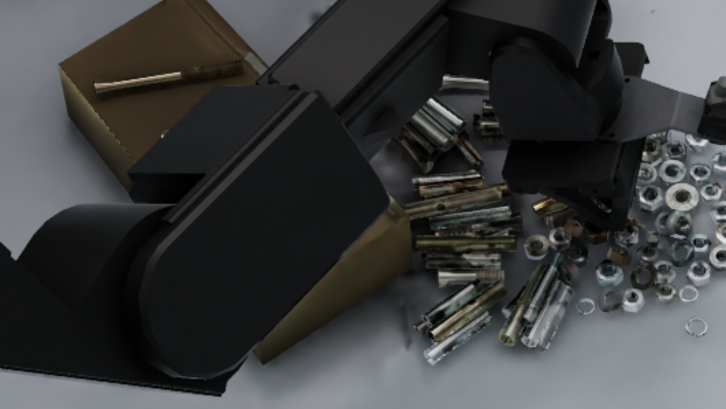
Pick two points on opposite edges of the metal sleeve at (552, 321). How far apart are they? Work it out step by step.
True size ≈ 4.4 cm
Opposite edges: (538, 351), (570, 287)
Size in pixels = sqrt((570 - 538)^2 + (351 - 287)^2) = 72 px
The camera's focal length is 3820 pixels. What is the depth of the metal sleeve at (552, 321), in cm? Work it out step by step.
Depth = focal length * true size / size in pixels = 3820 * 4.4 / 72 = 233.4 cm
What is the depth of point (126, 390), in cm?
221.0
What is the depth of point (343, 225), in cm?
200.5
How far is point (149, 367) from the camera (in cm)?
195.0
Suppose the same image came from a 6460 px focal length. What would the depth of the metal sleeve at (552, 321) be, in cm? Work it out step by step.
Depth = focal length * true size / size in pixels = 6460 * 4.4 / 72 = 394.8 cm
